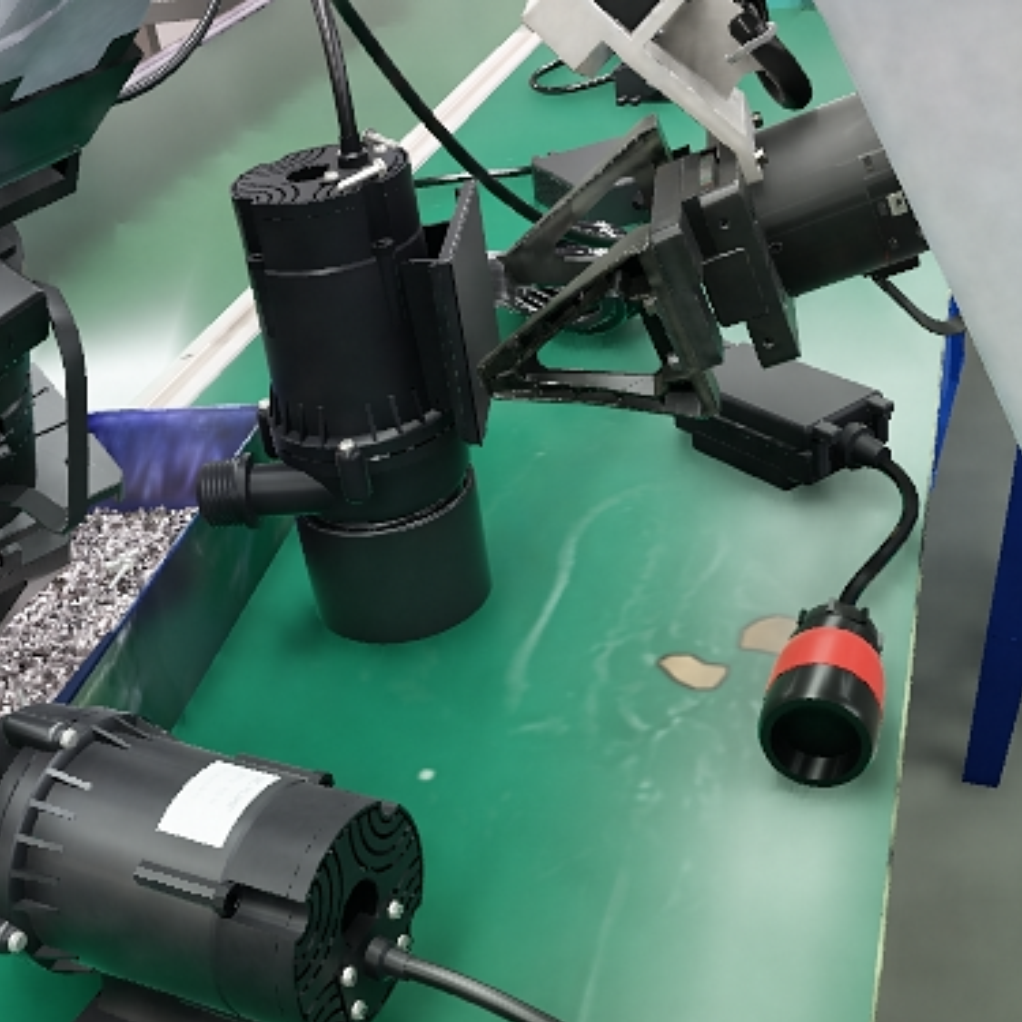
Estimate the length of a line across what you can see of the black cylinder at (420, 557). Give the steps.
Real size ≈ 7.2 cm
Opposite edges: (313, 592), (484, 538)
Apparent size = sqrt((484 - 313)^2 + (592 - 538)^2) = 179 px
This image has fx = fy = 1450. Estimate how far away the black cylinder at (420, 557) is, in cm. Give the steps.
Distance = focal length * real size / apparent size = 1450 * 7.2 / 179 = 58.3 cm
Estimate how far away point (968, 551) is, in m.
1.843
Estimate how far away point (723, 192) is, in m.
0.444
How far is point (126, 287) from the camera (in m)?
1.000
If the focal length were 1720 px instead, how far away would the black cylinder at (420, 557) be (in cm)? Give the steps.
Distance = focal length * real size / apparent size = 1720 * 7.2 / 179 = 69.2 cm
